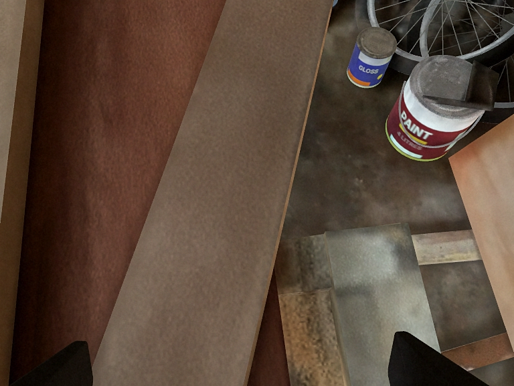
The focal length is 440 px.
[request] Measure how far the surface at (124, 84) is from the gripper's fingertips. Report lengths in meters. No need to be exact. Number only.
[reply] 0.15
[request] does the tool need to go right to center on the surface at (35, 250)
[reply] no
[request] 0.062 meters forward along the gripper axis — would that still leave it short of the surface at (215, 106)?
[reply] yes
[request] how far left or right do the fingers have to go to be in line with the surface at (215, 106)
Report lengths in meters. No need to be exact. Number only. Use signs: + is right.
[reply] -0.01
